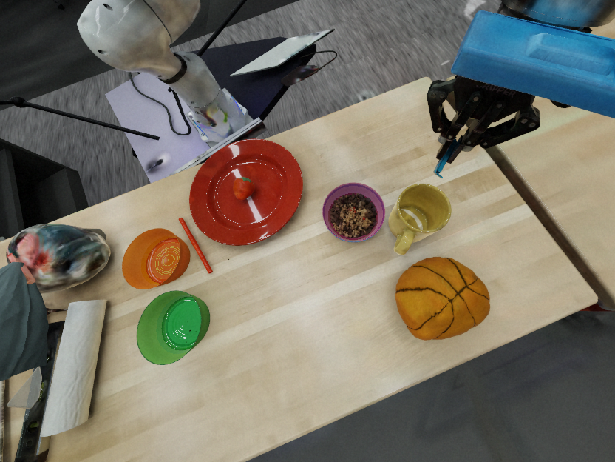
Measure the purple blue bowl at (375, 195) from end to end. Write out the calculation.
True size ≈ 12.1 cm
Edge pixels: (322, 211), (384, 211)
Size in pixels = 384 − 322 = 62 px
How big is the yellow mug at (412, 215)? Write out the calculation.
True size ≈ 11.8 cm
Edge pixels: (391, 231), (444, 193)
Size in pixels = √((444 − 391)² + (231 − 193)²) = 65 px
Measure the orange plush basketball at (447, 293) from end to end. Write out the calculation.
True size ≈ 13.6 cm
Edge pixels: (400, 317), (480, 277)
Size in pixels = √((480 − 400)² + (317 − 277)²) = 89 px
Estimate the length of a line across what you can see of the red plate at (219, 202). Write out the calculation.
True size ≈ 25.9 cm
Edge pixels: (193, 219), (299, 165)
Size in pixels = √((299 − 193)² + (219 − 165)²) = 119 px
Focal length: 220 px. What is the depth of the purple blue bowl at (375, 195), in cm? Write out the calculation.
Distance from the camera = focal length × true size / size in pixels = 220 × 12.1 / 62 = 42.9 cm
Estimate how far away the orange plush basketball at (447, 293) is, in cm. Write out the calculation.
Distance from the camera = focal length × true size / size in pixels = 220 × 13.6 / 89 = 33.6 cm
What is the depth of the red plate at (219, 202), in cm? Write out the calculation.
Distance from the camera = focal length × true size / size in pixels = 220 × 25.9 / 119 = 47.9 cm
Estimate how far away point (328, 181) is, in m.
0.51
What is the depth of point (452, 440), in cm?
109.2
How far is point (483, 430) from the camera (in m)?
1.09
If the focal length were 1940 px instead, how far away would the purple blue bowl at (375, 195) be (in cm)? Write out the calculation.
Distance from the camera = focal length × true size / size in pixels = 1940 × 12.1 / 62 = 378.6 cm
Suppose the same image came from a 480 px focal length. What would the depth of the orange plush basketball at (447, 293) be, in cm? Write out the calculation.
Distance from the camera = focal length × true size / size in pixels = 480 × 13.6 / 89 = 73.3 cm
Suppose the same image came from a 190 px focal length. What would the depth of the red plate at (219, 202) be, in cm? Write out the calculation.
Distance from the camera = focal length × true size / size in pixels = 190 × 25.9 / 119 = 41.4 cm
